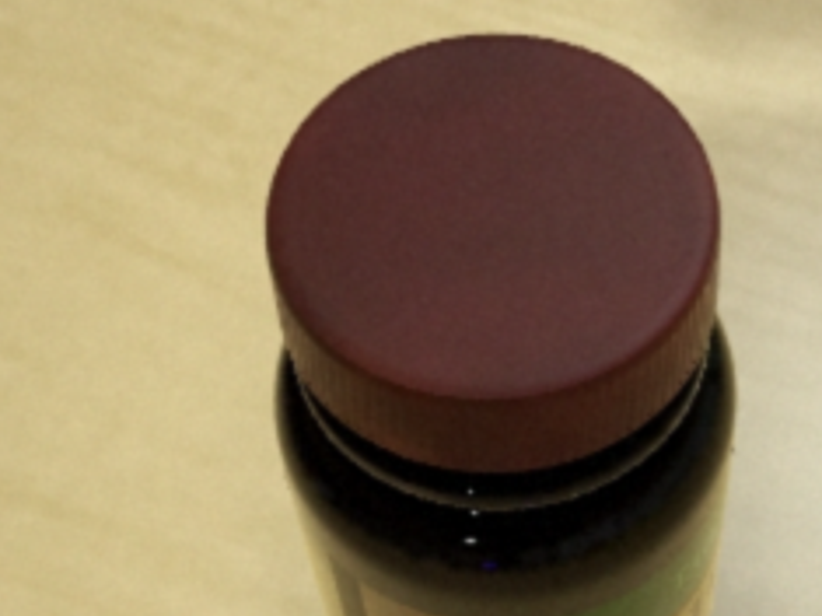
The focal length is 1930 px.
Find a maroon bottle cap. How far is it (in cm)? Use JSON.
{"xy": [550, 169], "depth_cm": 17.0}
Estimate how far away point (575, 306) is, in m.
0.163
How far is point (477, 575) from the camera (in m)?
0.182
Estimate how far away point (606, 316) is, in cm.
16.3
